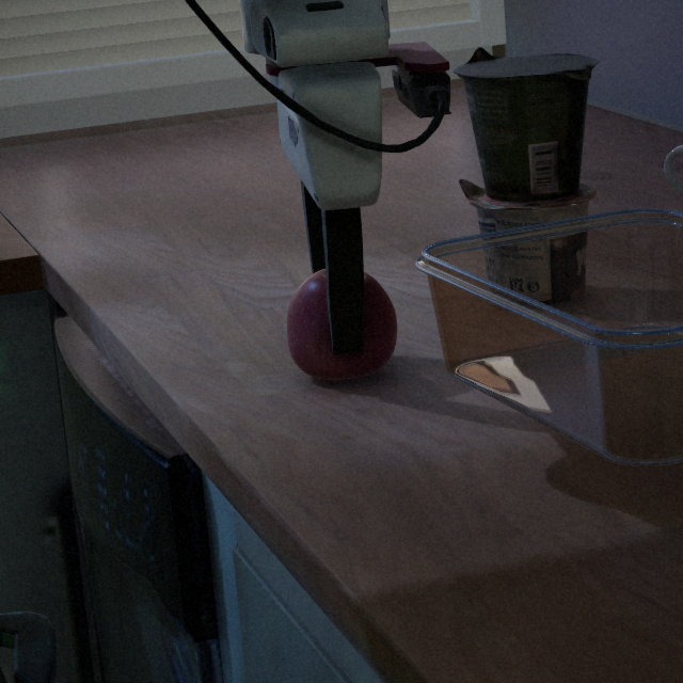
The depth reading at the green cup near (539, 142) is 1.42 m.
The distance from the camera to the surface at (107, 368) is 1.55 m.
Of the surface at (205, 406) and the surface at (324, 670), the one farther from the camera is the surface at (205, 406).
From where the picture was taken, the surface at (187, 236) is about 1.76 m away.
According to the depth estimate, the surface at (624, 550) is 1.00 m from the camera.
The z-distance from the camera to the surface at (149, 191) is 1.97 m.
